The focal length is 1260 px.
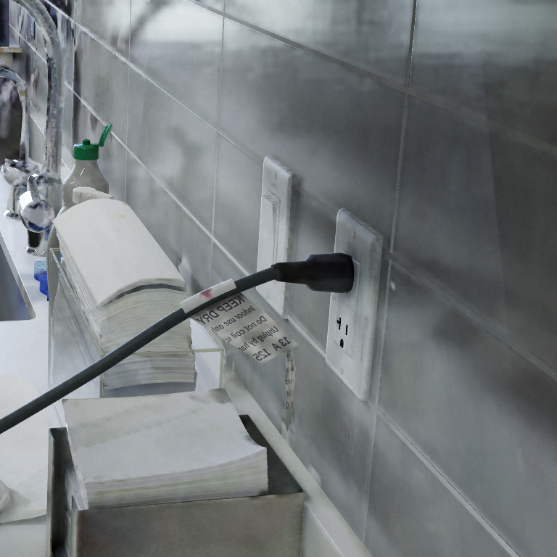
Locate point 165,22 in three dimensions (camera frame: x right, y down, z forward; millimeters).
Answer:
(-119, -269, 1320)

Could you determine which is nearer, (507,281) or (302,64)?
(507,281)

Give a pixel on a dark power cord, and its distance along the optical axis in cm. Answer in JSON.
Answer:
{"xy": [77, 382], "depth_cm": 79.1}

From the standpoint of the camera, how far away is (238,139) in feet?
3.553

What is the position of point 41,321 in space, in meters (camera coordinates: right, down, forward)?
(-0.285, 0.052, 1.513)

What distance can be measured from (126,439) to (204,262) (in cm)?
32.4

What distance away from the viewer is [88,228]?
119.5 cm

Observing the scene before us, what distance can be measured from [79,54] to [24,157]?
7.84 inches

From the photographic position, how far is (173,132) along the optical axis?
130.4 centimetres

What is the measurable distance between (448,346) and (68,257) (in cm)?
57.7

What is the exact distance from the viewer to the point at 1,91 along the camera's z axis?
2.185 metres

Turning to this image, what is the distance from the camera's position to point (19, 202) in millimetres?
1725

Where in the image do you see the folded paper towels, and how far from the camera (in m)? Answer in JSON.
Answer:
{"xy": [97, 241], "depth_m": 1.157}

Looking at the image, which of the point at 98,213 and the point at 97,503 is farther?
the point at 98,213

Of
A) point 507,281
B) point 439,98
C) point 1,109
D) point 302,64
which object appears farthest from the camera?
point 1,109

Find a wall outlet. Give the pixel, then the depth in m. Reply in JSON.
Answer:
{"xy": [352, 332], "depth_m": 0.829}

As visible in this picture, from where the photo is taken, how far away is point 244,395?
3.525ft

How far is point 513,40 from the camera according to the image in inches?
24.77

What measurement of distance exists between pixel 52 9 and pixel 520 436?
158.5 centimetres

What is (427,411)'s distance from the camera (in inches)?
29.14
